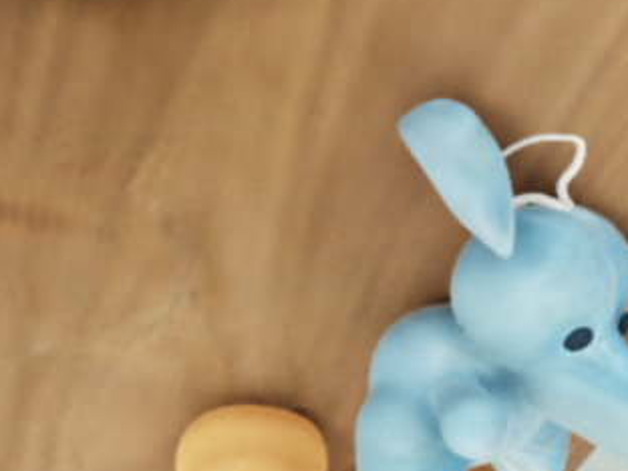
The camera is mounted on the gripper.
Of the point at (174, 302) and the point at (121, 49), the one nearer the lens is the point at (121, 49).
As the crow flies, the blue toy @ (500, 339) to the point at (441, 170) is three centimetres.
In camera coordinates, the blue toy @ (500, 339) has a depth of fourteen centimetres.
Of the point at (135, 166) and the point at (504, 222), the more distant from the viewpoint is the point at (135, 166).
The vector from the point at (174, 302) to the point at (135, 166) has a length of four centimetres.
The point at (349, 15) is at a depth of fourteen centimetres.
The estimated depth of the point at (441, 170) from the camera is thirteen centimetres.
